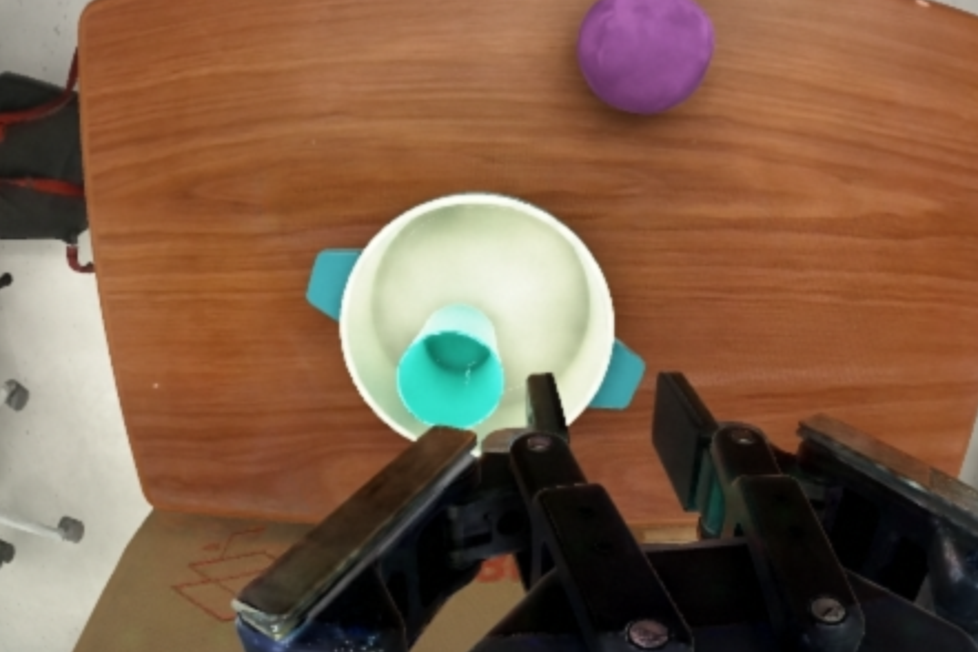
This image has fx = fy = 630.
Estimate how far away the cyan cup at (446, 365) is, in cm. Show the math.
True size ≈ 5.1 cm
Edge pixels: (399, 365), (501, 365)
Size in pixels = 501 − 399 = 102 px
Depth = focal length × true size / size in pixels = 630 × 5.1 / 102 = 31.5 cm
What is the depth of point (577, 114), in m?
0.30
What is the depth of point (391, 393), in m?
0.32
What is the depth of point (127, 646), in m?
0.33
